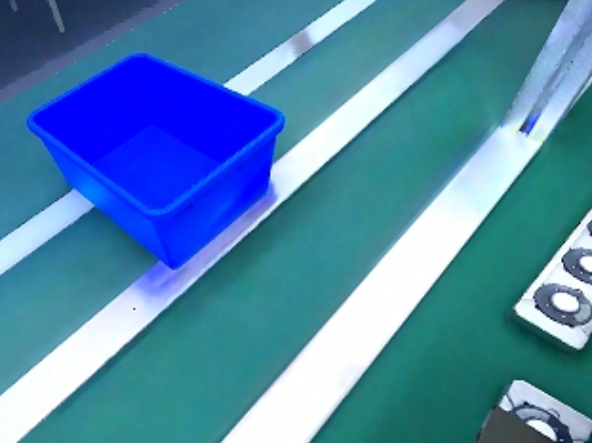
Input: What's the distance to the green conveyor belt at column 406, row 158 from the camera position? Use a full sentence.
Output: The green conveyor belt at column 406, row 158 lies at roughly 52.8 cm from the camera.
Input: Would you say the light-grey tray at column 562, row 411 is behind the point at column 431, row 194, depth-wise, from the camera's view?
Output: No
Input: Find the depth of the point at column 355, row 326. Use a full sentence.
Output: The point at column 355, row 326 appears at a camera distance of 37.8 cm.
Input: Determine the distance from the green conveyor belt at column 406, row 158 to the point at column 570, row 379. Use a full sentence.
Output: The distance separating the green conveyor belt at column 406, row 158 and the point at column 570, row 379 is roughly 25.5 cm.
